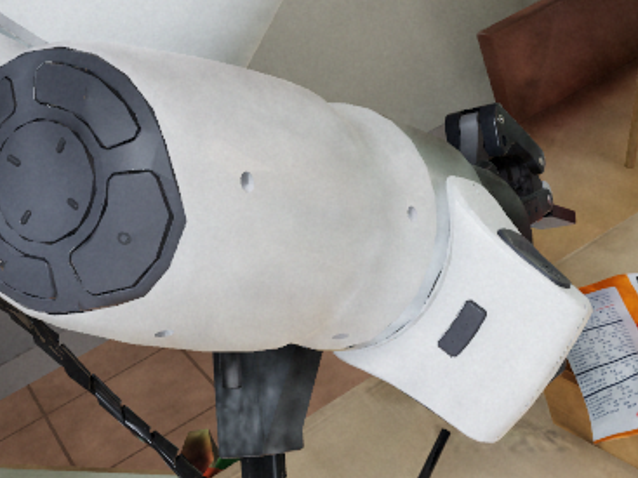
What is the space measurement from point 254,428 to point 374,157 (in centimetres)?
15.5

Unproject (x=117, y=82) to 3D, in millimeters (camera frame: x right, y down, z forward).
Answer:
(-49, -39, 280)

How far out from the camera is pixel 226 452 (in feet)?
1.551

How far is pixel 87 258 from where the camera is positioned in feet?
0.923

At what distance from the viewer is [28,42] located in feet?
1.144

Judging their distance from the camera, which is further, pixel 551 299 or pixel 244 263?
pixel 551 299

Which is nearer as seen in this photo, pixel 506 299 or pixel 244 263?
pixel 244 263

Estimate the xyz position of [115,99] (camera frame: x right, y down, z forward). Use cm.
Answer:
(-5.0, -3.4, 27.8)

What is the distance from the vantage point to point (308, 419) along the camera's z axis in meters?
0.838

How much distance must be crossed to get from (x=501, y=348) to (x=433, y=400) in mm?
32

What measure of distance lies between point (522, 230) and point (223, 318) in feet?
0.589

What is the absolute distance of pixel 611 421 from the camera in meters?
0.620

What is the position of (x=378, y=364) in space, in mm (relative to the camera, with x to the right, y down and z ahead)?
(21, 45, 390)

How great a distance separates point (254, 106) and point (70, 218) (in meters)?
0.058

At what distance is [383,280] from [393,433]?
1.485 feet

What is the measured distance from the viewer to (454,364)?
1.241 ft

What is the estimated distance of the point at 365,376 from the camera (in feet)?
8.120

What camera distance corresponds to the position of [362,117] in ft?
1.221

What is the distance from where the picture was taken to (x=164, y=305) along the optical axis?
0.288 m

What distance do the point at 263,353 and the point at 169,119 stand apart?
0.195 m
